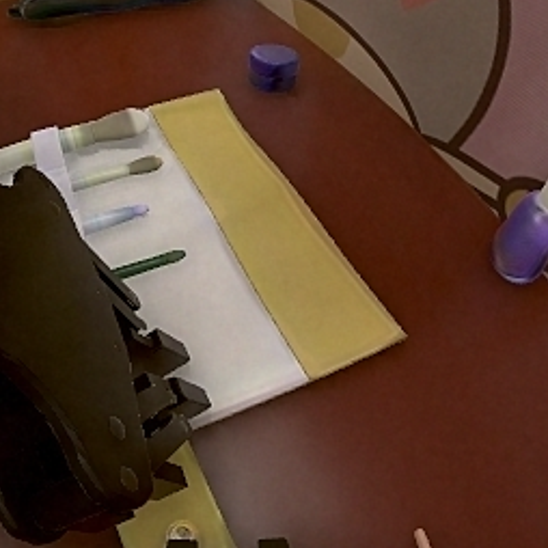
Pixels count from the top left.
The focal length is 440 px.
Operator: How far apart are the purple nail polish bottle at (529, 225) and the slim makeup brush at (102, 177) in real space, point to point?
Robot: My estimate is 20.3cm.
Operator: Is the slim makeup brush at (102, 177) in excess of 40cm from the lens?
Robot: No
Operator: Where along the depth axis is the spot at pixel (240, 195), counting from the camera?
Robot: 20.2cm or so.
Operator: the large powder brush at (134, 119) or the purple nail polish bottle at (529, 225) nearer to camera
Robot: The closer one is the purple nail polish bottle.
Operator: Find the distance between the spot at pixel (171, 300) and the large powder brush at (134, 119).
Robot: That's roughly 11.3cm.
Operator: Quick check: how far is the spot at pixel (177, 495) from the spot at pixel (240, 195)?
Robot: Approximately 13.4cm.
